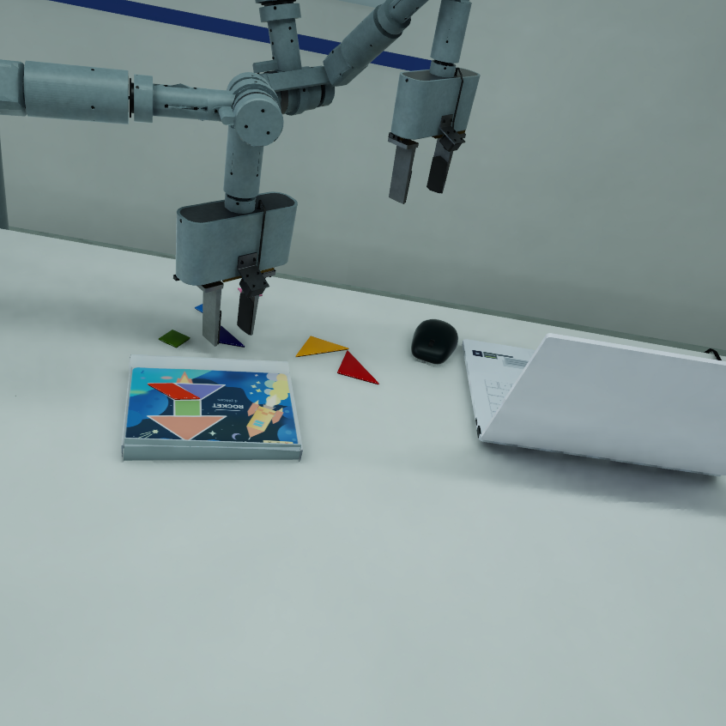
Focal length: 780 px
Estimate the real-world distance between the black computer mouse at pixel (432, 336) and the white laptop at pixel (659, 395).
Approximately 0.360 m.
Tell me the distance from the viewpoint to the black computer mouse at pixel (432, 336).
Approximately 1.111 m.
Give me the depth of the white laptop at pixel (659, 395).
Approximately 0.833 m.
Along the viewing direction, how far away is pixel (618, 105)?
Approximately 2.303 m.
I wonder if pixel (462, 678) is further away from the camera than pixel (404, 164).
No.
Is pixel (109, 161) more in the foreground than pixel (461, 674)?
No.
